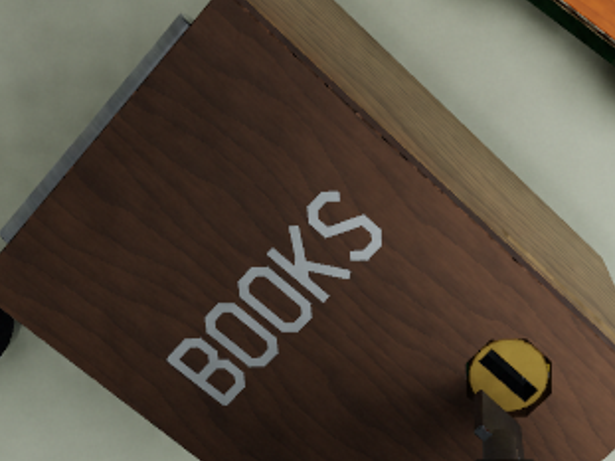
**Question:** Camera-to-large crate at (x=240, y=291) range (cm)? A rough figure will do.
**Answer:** 18

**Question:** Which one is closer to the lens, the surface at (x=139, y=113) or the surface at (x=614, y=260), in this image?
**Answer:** surface at (x=139, y=113)

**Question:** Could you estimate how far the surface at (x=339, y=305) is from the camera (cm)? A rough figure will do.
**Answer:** 18

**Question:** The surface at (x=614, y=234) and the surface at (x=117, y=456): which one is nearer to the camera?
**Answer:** surface at (x=614, y=234)

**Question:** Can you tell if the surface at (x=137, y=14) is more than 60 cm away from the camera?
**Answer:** No

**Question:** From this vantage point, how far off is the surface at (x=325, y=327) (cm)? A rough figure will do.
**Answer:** 18

